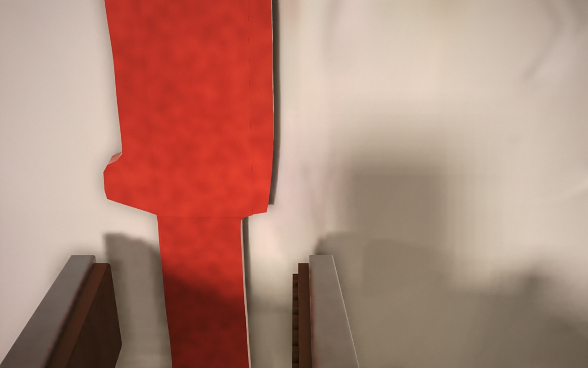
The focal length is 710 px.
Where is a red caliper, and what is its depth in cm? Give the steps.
Pixel: (197, 155)
Edge pixels: (103, 184), (270, 184)
Span in the image = 270 − 103 = 167 px
Real span ≈ 3.1 cm
Distance from the camera = focal length × real span ÷ span in the image = 710 × 3.1 ÷ 167 = 13.2 cm
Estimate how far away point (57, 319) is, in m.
0.114
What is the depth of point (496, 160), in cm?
13.5
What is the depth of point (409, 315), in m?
0.151
